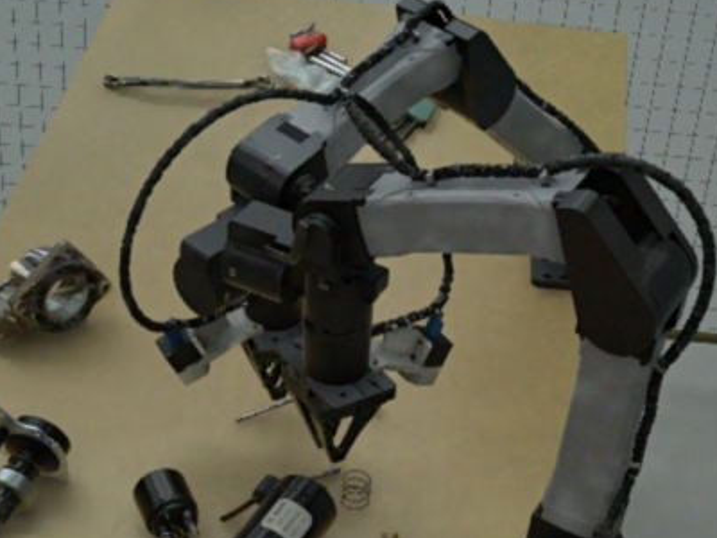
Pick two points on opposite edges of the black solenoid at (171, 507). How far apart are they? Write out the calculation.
Actual size ≈ 4.9 cm
Opposite edges: (141, 515), (195, 501)
Apparent size = sqrt((195 - 141)^2 + (515 - 501)^2) = 56 px
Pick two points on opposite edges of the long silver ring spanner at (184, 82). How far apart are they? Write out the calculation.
Actual size ≈ 21.2 cm
Opposite edges: (104, 82), (274, 82)
Apparent size = 274 - 104 = 170 px
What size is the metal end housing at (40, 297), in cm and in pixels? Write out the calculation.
Actual size ≈ 11.6 cm
Opposite edges: (3, 338), (82, 254)
Apparent size = sqrt((82 - 3)^2 + (338 - 254)^2) = 115 px
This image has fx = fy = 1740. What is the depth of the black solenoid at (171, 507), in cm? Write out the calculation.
Distance = focal length * actual size / apparent size = 1740 * 4.9 / 56 = 152.2 cm
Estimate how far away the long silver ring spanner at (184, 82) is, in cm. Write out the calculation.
Distance = focal length * actual size / apparent size = 1740 * 21.2 / 170 = 217.0 cm
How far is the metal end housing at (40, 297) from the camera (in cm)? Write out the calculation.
Distance = focal length * actual size / apparent size = 1740 * 11.6 / 115 = 175.5 cm
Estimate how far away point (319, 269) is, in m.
1.380
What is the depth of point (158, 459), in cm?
166.3
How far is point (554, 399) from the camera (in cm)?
179.0
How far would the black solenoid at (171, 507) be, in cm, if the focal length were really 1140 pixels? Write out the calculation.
Distance = focal length * actual size / apparent size = 1140 * 4.9 / 56 = 99.8 cm
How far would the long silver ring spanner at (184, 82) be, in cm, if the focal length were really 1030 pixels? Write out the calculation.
Distance = focal length * actual size / apparent size = 1030 * 21.2 / 170 = 128.4 cm
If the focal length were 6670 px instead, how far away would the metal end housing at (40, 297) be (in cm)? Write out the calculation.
Distance = focal length * actual size / apparent size = 6670 * 11.6 / 115 = 672.8 cm
